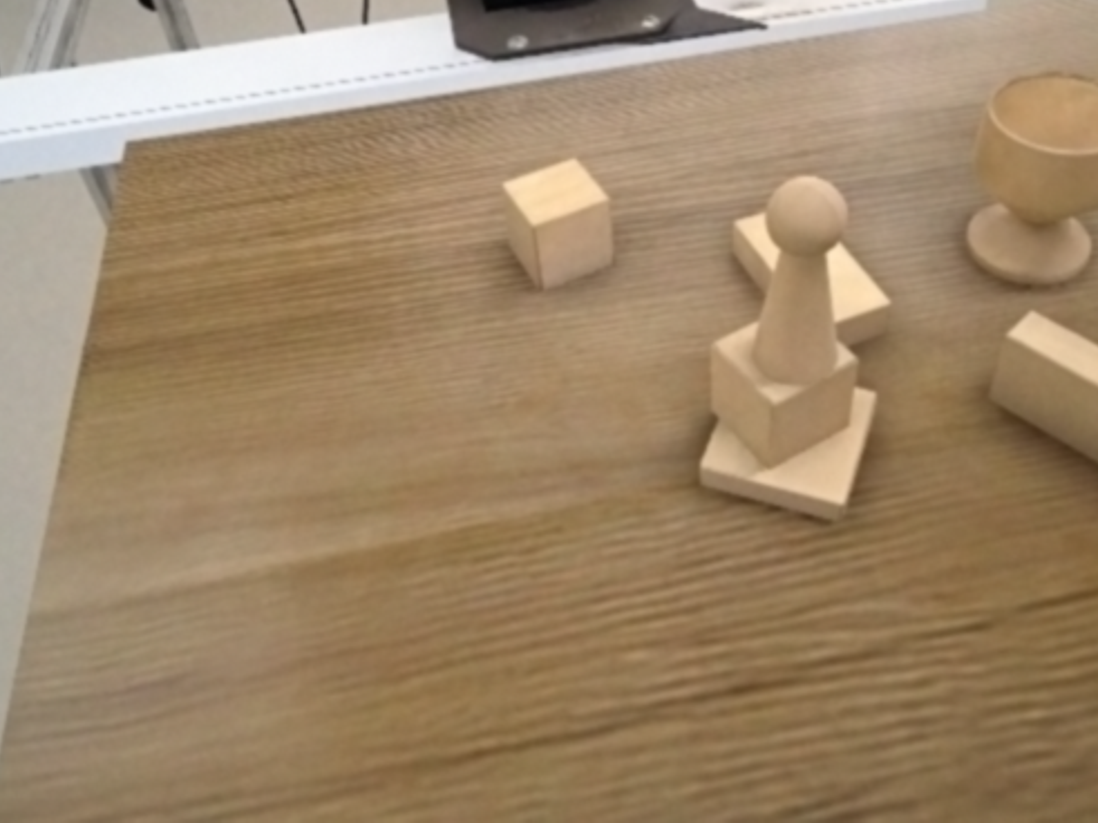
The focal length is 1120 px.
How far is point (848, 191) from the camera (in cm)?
43.2
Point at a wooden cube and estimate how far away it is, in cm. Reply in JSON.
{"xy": [739, 390], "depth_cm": 32.3}
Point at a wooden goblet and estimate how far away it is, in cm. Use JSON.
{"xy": [1072, 162], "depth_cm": 34.8}
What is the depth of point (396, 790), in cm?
27.9
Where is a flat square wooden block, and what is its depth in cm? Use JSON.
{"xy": [806, 473], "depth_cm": 32.7}
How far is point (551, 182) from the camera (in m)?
0.400
